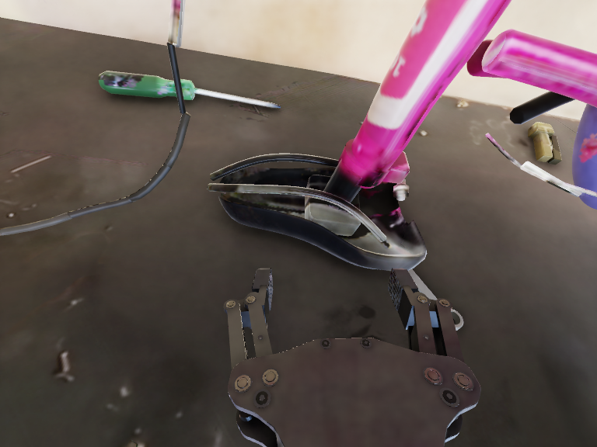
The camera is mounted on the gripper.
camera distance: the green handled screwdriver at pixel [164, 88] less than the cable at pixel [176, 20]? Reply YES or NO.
NO.
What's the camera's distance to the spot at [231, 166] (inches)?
7.9in.
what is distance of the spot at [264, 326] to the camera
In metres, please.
0.120m.
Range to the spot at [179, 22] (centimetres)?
12.1cm.
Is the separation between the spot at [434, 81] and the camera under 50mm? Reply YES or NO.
NO.
